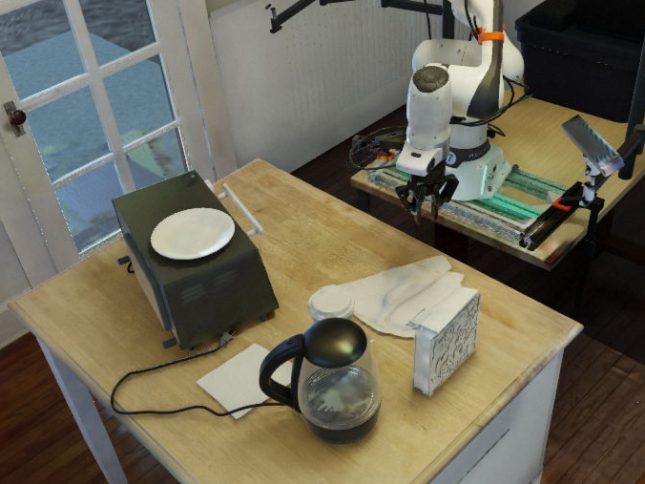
- the power cord near [224, 340] camera depth: 1.59 m
- Euclidean the napkin holder near [445, 305]–the power cord near [224, 340]: 0.49 m
- the surface at [345, 456] z-depth: 1.35 m
- farther from viewpoint the napkin holder near [445, 305] vs the surface at [187, 185]: the surface at [187, 185]
- the surface at [191, 284] depth value: 1.48 m
- farther one between the glass electric kettle near [341, 355] and the toaster oven near [186, 291]: the toaster oven
- the surface at [245, 370]-to-surface at [54, 189] depth gap: 1.33 m
